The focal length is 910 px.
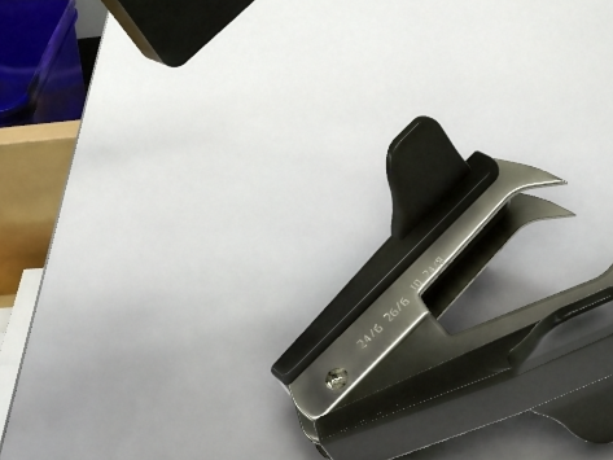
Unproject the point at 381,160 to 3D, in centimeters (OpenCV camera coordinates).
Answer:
(1.7, -1.5, 20.4)

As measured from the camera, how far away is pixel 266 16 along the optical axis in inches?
10.18

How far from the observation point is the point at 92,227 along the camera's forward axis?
0.195m

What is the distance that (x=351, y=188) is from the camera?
0.198 meters

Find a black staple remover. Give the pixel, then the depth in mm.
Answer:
(394, 402), 134 mm

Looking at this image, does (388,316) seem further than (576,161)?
No

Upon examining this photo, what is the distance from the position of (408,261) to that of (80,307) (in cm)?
6.7

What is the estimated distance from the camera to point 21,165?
361 millimetres

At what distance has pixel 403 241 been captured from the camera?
15.2cm

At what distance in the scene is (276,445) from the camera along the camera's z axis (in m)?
0.149

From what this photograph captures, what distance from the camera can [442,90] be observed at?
223 mm

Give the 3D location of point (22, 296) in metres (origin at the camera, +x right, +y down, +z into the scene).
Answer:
(-0.117, 0.027, 0.368)

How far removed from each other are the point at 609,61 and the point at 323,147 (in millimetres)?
74

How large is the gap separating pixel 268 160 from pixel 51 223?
0.202m

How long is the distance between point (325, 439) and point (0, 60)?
160.9 centimetres

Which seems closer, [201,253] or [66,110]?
[201,253]

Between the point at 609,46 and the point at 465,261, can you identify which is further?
the point at 609,46

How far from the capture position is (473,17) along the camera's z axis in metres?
0.248
